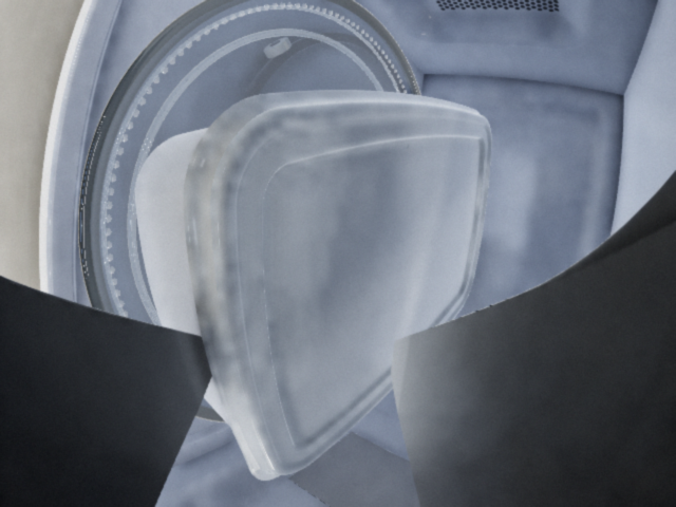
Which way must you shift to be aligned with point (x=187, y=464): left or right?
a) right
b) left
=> b
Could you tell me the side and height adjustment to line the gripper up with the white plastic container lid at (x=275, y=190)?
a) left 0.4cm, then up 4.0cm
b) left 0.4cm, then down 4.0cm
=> a
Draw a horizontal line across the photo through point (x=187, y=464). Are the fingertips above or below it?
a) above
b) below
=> a
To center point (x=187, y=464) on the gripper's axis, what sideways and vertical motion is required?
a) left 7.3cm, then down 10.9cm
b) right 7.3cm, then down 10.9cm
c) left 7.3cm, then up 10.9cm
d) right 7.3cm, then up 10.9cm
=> a
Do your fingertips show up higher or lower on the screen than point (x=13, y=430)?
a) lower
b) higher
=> b
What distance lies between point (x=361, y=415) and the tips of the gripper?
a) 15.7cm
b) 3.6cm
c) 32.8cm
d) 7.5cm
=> d
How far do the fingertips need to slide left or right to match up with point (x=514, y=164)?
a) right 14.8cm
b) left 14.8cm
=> a
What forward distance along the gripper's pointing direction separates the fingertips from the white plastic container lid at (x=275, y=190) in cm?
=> 0.9cm
